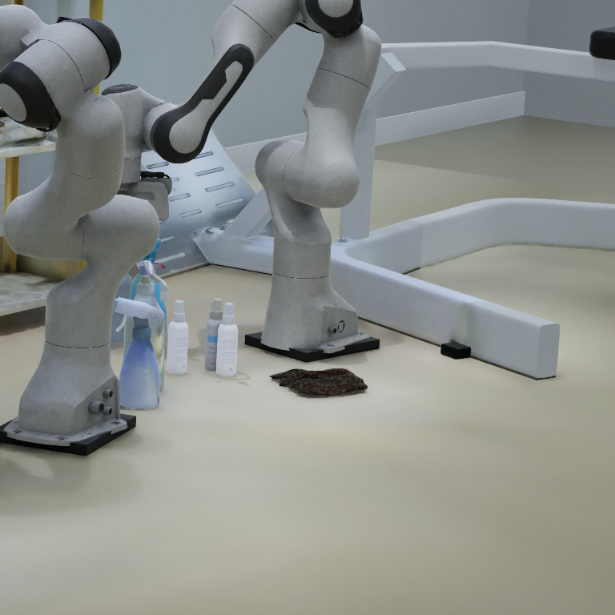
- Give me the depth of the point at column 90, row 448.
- 4.00 metres.
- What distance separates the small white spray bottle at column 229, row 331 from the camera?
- 4.52 metres.
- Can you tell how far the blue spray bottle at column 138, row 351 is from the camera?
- 4.28 metres.
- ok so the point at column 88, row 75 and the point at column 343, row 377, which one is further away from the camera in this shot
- The point at column 343, row 377.
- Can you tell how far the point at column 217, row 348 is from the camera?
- 4.54 metres.
